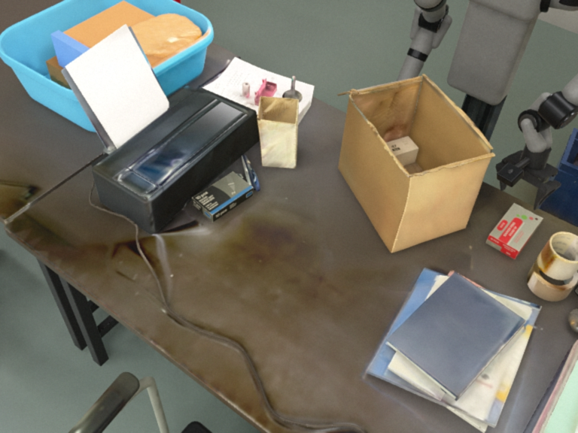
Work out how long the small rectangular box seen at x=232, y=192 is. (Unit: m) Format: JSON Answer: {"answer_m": 0.14}
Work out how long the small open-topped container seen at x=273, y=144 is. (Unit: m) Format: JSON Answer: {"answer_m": 0.18}
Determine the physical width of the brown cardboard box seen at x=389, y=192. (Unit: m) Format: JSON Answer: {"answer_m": 0.37}
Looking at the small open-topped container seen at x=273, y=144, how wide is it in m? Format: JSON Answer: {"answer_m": 0.10}
